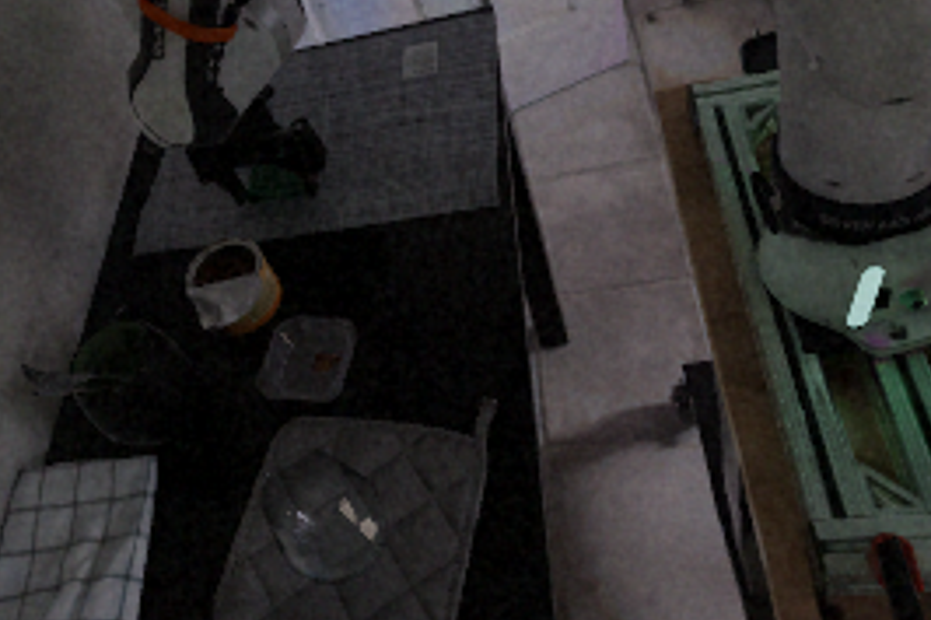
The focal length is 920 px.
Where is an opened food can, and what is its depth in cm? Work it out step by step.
Position in the image: (257, 299)
Edges: (211, 245), (254, 332)
Apparent size = sqrt((254 - 211)^2 + (332 - 245)^2) = 97 px
Actual size ≈ 10.6 cm
Depth = focal length * actual size / apparent size = 920 * 10.6 / 97 = 100.5 cm
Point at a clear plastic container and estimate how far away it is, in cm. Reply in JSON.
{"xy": [302, 383], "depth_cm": 90.3}
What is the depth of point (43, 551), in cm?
85.3
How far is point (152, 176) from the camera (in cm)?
119.5
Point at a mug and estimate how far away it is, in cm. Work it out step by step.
Position in the image: (124, 341)
Edges: (88, 336), (181, 430)
Apparent size = sqrt((181 - 88)^2 + (430 - 336)^2) = 132 px
Actual size ≈ 12.8 cm
Depth = focal length * actual size / apparent size = 920 * 12.8 / 132 = 89.2 cm
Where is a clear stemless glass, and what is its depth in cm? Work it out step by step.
Position in the image: (309, 513)
Edges: (273, 465), (370, 563)
Apparent size = sqrt((370 - 273)^2 + (563 - 465)^2) = 138 px
Actual size ≈ 10.6 cm
Depth = focal length * actual size / apparent size = 920 * 10.6 / 138 = 70.7 cm
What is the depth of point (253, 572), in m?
0.780
